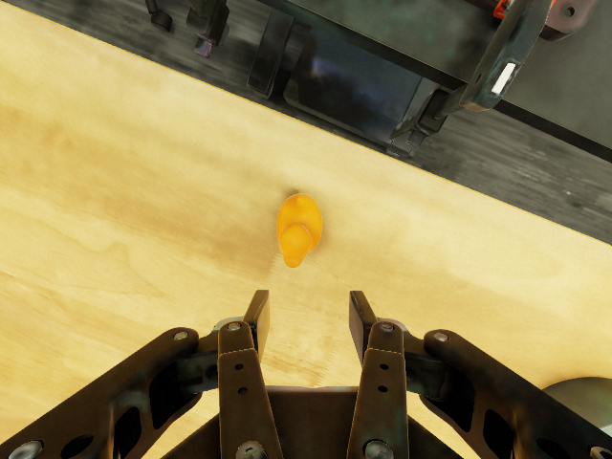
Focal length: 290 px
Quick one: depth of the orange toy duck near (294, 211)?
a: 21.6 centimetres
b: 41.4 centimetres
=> a
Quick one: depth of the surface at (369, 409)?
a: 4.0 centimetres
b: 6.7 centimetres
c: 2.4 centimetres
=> b
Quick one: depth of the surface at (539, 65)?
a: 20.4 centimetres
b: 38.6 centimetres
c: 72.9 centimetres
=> a
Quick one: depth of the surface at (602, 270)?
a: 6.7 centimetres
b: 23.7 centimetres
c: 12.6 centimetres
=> b
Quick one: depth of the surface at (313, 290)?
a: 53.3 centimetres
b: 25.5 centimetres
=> b
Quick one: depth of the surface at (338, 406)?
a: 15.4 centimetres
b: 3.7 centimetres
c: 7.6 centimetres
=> c
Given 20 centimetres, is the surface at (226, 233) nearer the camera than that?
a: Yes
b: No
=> b
